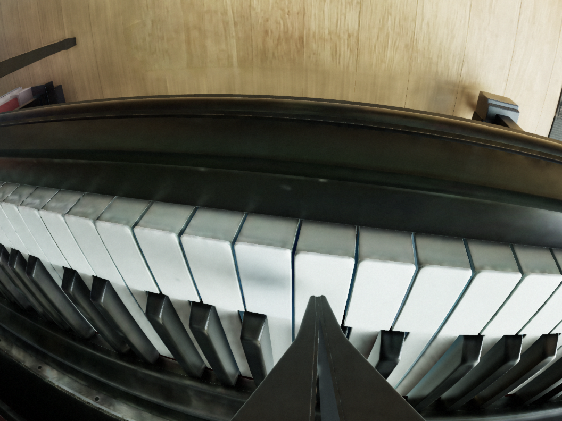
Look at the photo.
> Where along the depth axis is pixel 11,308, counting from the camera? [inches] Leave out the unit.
9.7
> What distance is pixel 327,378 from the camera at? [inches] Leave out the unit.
3.3
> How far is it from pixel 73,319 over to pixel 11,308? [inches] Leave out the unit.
4.8
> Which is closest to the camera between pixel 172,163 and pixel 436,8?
pixel 172,163
